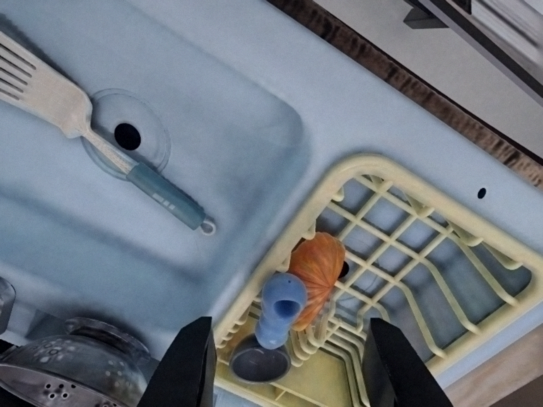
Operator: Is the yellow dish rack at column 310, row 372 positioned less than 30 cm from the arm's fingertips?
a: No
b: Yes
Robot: b
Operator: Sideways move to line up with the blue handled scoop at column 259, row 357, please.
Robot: left: 1.5 cm
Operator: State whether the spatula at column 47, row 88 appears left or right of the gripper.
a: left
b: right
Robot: a
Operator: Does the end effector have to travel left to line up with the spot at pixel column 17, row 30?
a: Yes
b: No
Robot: a
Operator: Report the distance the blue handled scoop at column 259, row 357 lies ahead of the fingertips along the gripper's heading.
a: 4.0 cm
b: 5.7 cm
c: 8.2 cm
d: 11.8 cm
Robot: b
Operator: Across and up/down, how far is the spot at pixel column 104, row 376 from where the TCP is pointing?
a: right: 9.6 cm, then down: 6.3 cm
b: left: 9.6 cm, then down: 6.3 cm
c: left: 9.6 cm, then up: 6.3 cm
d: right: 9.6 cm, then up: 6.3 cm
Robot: b
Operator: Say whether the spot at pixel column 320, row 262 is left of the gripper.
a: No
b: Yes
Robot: a
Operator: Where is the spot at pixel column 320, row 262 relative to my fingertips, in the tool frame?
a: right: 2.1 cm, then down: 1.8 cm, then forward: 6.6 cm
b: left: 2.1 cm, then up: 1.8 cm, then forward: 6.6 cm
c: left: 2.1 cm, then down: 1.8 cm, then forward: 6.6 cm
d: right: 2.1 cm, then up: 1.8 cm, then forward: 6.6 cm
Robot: a
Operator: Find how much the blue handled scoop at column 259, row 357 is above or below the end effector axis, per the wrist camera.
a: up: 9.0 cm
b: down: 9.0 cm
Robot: b
